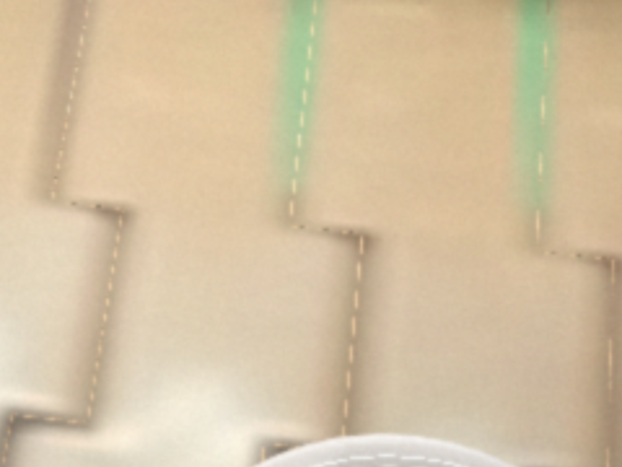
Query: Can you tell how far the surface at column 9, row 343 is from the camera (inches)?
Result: Approx. 7.0 in.
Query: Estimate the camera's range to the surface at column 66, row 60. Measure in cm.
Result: Approx. 19.7 cm.
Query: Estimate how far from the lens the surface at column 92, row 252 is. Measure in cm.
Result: Approx. 18.4 cm.
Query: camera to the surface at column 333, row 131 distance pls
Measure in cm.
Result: Approx. 19.4 cm.
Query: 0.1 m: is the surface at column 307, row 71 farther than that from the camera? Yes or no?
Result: Yes.
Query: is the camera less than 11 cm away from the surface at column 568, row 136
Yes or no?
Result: No.
